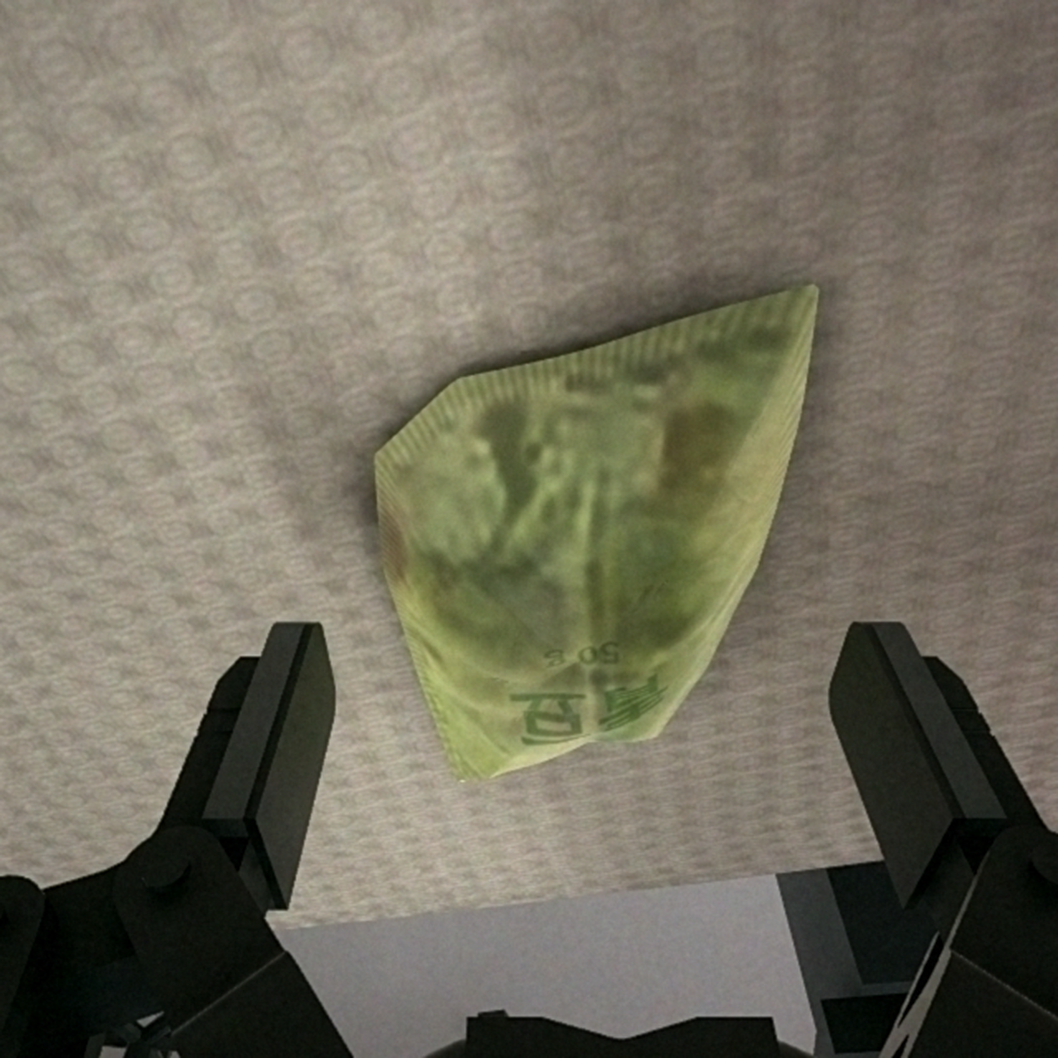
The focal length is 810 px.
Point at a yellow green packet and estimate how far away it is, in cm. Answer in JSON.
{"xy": [587, 505], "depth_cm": 13.4}
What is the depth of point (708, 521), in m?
0.133
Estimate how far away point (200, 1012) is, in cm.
7.9
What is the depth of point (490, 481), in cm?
13.7
